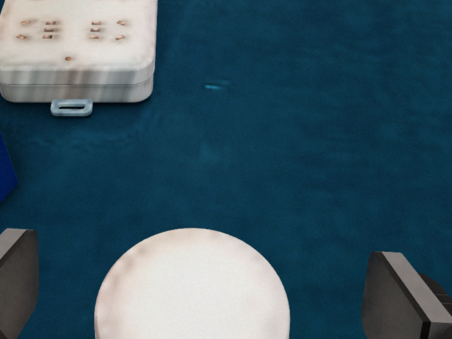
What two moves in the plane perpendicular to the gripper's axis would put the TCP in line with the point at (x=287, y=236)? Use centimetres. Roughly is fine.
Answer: 4 centimetres right, 4 centimetres down
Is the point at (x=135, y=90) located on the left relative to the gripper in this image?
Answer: yes
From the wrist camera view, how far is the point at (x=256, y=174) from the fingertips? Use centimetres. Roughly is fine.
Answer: 15 centimetres
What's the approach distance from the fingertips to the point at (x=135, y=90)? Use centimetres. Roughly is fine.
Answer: 18 centimetres
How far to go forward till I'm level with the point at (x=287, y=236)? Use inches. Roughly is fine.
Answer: 5 inches
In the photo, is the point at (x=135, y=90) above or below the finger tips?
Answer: above
